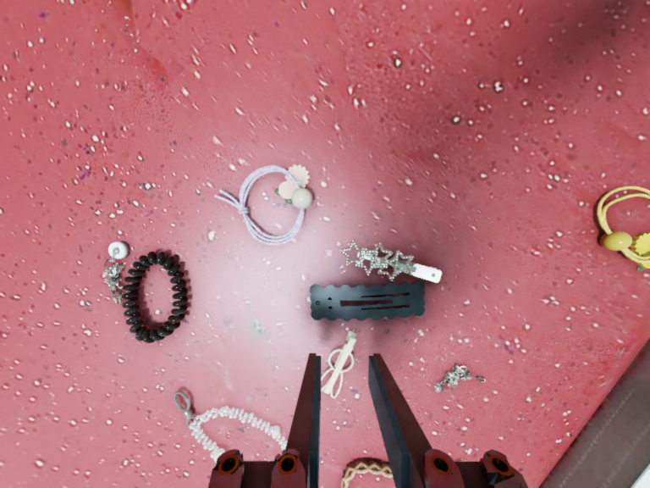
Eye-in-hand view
How far away from the viewer does the tan braided hair tie at x=368, y=465 sit?
A: 15.6 in B: 10.4 in C: 23.4 in D: 6.9 in

D: 6.9 in

For a two-finger grasp, how wide is the black coil hair tie at x=157, y=258?
A: 3.9 in B: 0.8 in C: 1.8 in

C: 1.8 in

